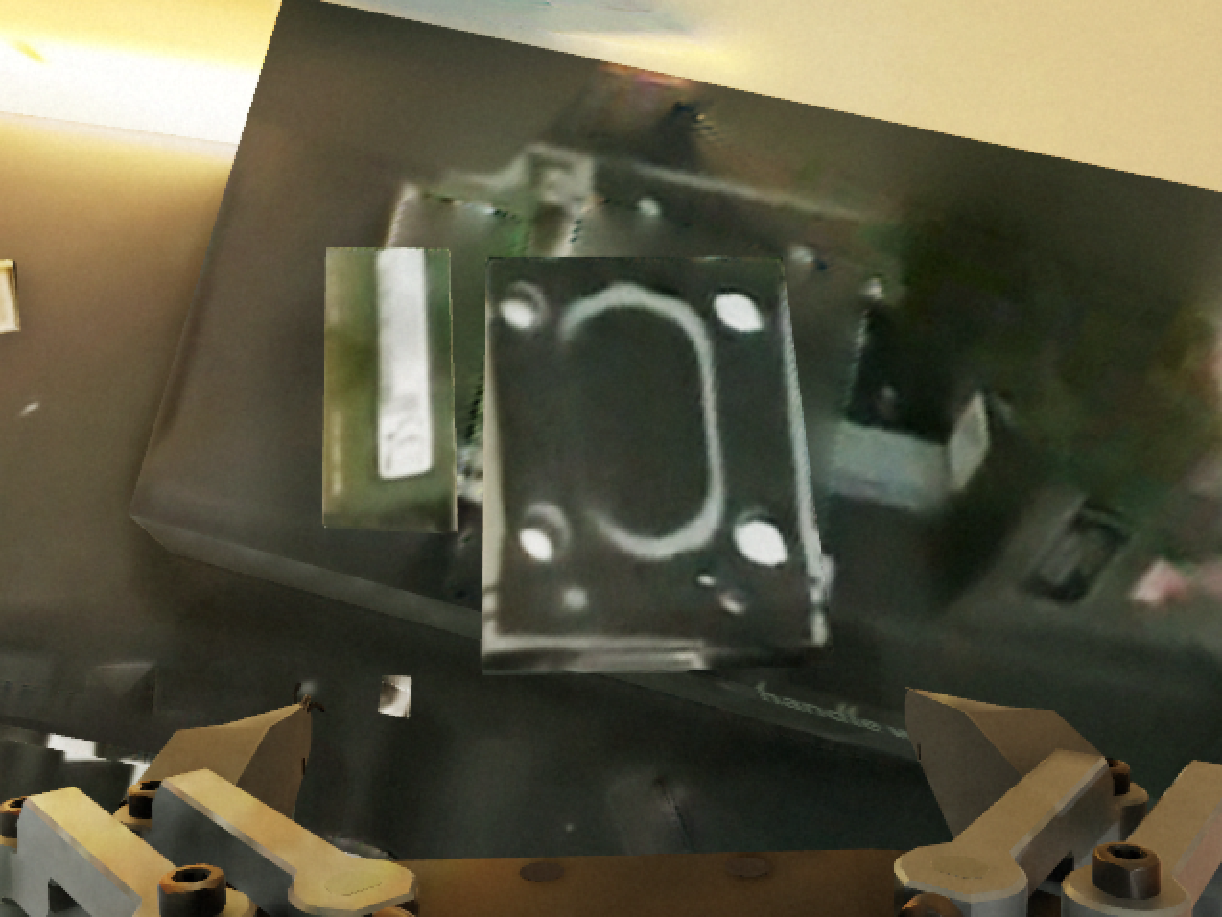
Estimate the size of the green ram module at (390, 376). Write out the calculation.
True span ~ 6.5 cm
Endpoints: (390, 249), (390, 530)
Span in the image = 530 - 249 = 281 px
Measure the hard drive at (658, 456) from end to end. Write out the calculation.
True span ~ 9.2 cm
Endpoints: (658, 257), (658, 672)
Span in the image = 672 - 257 = 415 px
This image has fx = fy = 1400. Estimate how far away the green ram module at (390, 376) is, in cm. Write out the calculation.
Distance = focal length * true span / span in the image = 1400 * 6.5 / 281 = 32.4 cm
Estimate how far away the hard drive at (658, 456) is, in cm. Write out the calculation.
Distance = focal length * true span / span in the image = 1400 * 9.2 / 415 = 31.0 cm
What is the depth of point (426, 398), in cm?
30.4
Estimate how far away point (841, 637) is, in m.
0.288
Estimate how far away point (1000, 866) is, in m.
0.120
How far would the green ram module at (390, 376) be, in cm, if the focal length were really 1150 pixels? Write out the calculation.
Distance = focal length * true span / span in the image = 1150 * 6.5 / 281 = 26.6 cm
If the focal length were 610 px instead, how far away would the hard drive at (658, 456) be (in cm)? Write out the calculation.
Distance = focal length * true span / span in the image = 610 * 9.2 / 415 = 13.5 cm
